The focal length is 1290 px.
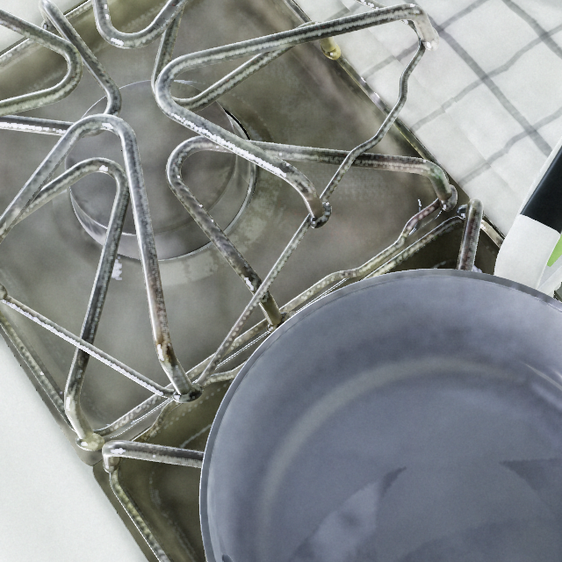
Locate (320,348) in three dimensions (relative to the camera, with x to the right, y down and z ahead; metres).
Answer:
(0.016, 0.027, 0.510)

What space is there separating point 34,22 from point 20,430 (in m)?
0.227

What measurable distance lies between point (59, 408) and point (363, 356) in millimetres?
153

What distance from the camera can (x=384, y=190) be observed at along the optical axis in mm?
651

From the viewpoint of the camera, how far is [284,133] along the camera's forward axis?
67.0 centimetres

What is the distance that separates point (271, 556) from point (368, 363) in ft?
0.293

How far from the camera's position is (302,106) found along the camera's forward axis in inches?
26.60

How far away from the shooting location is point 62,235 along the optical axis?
659 mm

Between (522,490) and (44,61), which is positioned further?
(44,61)

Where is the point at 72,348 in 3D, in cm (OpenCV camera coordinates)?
(-10.3, 3.3, 63.7)

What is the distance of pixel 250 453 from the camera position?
519mm

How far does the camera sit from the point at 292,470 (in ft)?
1.753

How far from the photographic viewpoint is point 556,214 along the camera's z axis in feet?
1.759

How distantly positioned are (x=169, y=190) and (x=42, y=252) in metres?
0.081

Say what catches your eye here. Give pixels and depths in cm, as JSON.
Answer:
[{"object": "grate", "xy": [313, 198], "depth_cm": 56.3}]

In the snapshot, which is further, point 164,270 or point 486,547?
point 164,270

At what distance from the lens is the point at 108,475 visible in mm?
586

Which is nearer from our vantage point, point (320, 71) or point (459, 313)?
point (459, 313)
